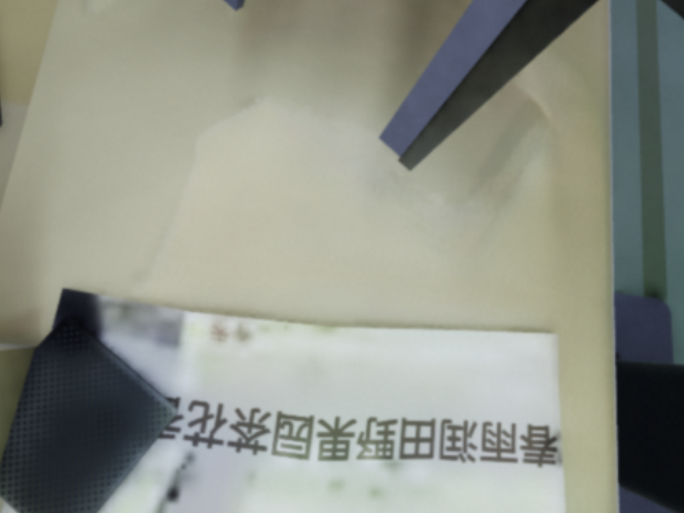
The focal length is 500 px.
point-to-point distance the grille at (95, 399)–the white printed sheet at (421, 460) ... 4.6 inches
point-to-point distance pixel (364, 308)–pixel (43, 117) ... 5.8 inches
point-to-point distance pixel (270, 120)–pixel (593, 414) ... 6.7 inches
point-to-point distance pixel (179, 208)–pixel (13, 79) ... 3.4 inches
the grille at (95, 399) depth ... 6.9 inches
